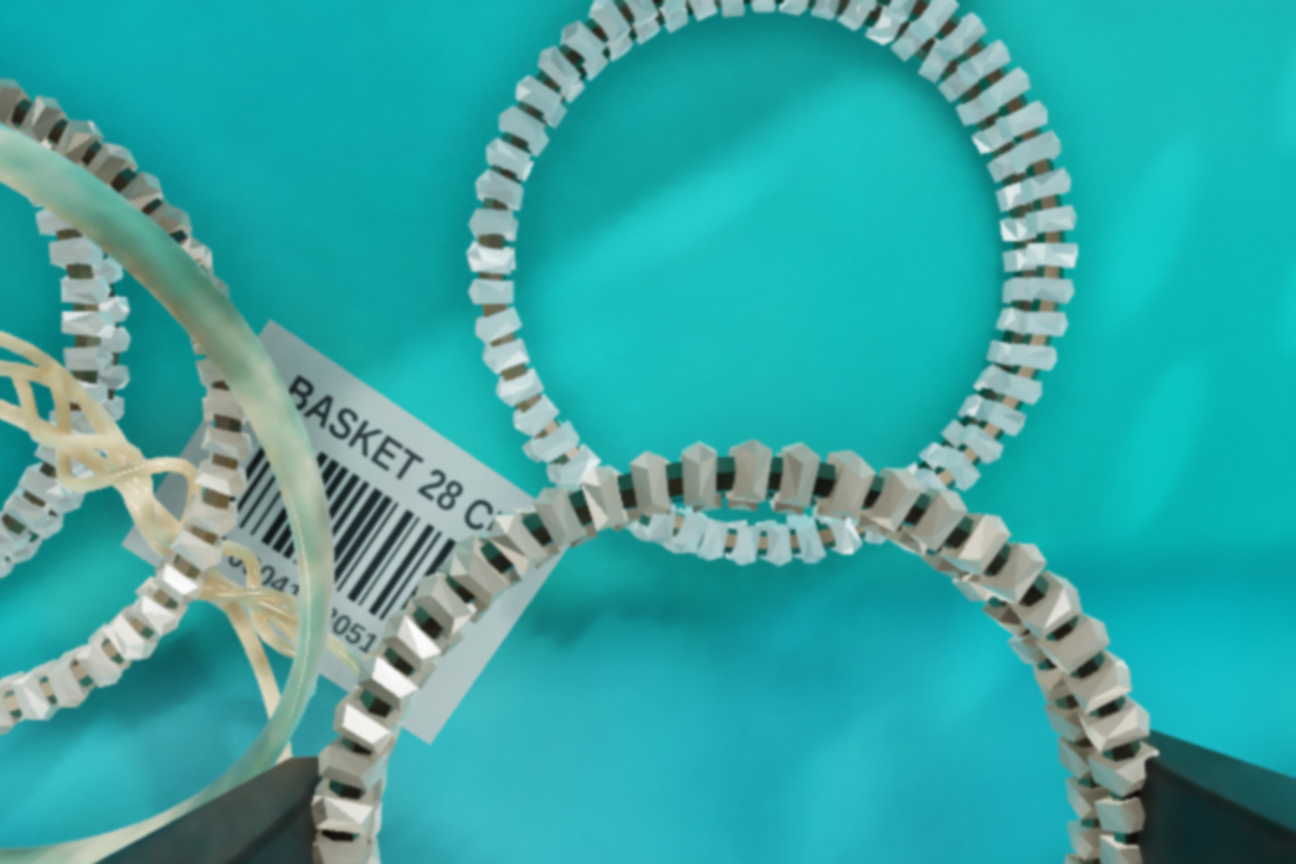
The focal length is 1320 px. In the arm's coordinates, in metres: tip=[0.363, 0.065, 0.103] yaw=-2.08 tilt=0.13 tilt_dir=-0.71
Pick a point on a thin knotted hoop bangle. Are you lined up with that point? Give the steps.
Thin knotted hoop bangle: pixel (128, 467)
Where the gripper would land: (655, 664)
Error right in the picture: about -0.053 m
Error up in the picture: about 0.028 m
Picture right, in the arm's axes = (cos(yaw), sin(yaw)) = (cos(-2.08), sin(-2.08)) = (-0.487, -0.873)
Picture up, in the arm's axes = (-sin(yaw), cos(yaw)) = (0.873, -0.487)
Move = error right * picture right + error up * picture up = -0.053 * (-0.487, -0.873) + 0.028 * (0.873, -0.487) = (0.050, 0.033) m
Goal = tip + move = (0.363, 0.065) + (0.050, 0.033) = (0.413, 0.098) m
Length of the move = sqrt(0.050^2 + 0.033^2) = 0.060 m
Lined up (within 0.02 m)? 0.060 >= 0.02, so no
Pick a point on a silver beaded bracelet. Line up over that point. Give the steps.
Silver beaded bracelet: pixel (1005, 110)
Where the gripper would land: (655, 664)
Error right in the picture: about 0.038 m
Error up in the picture: about 0.060 m
Picture right, in the arm's axes = (cos(yaw), sin(yaw)) = (cos(-2.08), sin(-2.08)) = (-0.487, -0.873)
Picture up, in the arm's axes = (-sin(yaw), cos(yaw)) = (0.873, -0.487)
Move = error right * picture right + error up * picture up = 0.038 * (-0.487, -0.873) + 0.060 * (0.873, -0.487) = (0.034, -0.062) m
Goal = tip + move = (0.363, 0.065) + (0.034, -0.062) = (0.397, 0.003) m
Length of the move = sqrt(0.034^2 + (-0.062)^2) = 0.071 m
Lined up before moving (within 0.02 m)? 0.071 >= 0.02, so no
